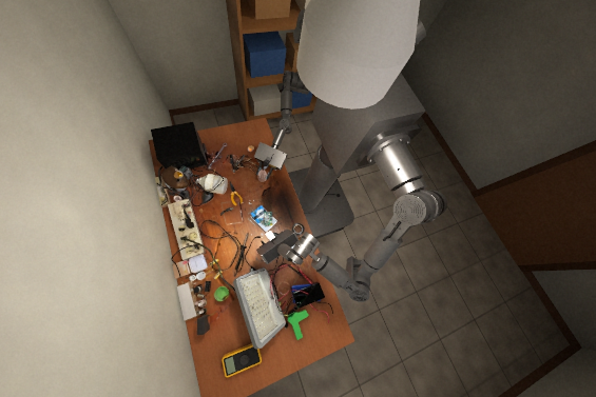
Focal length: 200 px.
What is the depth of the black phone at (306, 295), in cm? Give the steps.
Real span: about 14.7 cm
Opposite edges: (294, 300), (322, 289)
Span in pixels = sqrt((322 - 294)^2 + (300 - 289)^2) = 30 px
Distance = focal length * real span / span in pixels = 200 * 14.7 / 30 = 98.0 cm
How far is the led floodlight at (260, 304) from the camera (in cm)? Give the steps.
Real span: about 27.8 cm
Opposite edges: (250, 270), (271, 337)
Span in pixels = sqrt((271 - 250)^2 + (337 - 270)^2) = 70 px
Distance = focal length * real span / span in pixels = 200 * 27.8 / 70 = 79.4 cm
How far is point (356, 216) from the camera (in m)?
1.999
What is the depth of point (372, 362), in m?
1.613
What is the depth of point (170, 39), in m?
1.507
